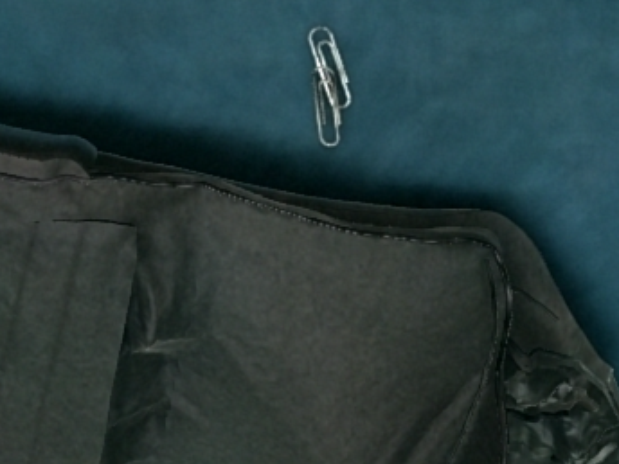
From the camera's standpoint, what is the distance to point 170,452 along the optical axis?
436 millimetres

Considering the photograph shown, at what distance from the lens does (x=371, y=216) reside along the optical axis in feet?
1.36

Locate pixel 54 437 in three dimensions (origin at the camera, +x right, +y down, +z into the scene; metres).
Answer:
(-0.083, 0.067, 0.420)

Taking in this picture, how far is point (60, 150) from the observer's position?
39.2 centimetres

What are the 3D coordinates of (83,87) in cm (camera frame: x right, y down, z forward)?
(-7.6, -4.9, 42.2)

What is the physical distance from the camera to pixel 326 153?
43.3cm

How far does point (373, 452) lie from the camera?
422mm

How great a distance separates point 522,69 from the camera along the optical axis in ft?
1.37

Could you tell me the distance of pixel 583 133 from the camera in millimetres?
429

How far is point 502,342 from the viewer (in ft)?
1.40

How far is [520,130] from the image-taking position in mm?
428

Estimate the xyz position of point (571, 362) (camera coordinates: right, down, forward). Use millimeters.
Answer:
(91, 45, 438)
